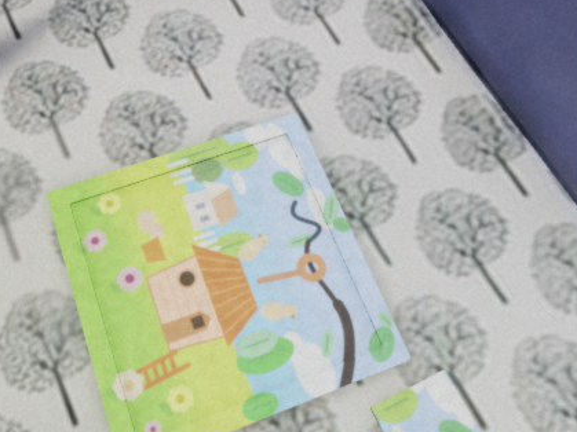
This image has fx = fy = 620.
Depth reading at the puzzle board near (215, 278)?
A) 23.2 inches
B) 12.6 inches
B)
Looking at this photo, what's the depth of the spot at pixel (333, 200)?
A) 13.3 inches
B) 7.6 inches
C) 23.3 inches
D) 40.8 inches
A)
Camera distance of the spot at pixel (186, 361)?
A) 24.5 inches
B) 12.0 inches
B)
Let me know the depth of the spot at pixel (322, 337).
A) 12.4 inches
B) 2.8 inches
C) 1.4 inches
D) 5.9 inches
A)
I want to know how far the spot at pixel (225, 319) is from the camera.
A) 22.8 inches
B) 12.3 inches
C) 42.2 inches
B)
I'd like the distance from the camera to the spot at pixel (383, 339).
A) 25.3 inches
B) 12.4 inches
B)
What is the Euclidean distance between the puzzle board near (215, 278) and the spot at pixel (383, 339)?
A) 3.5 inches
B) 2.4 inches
A)
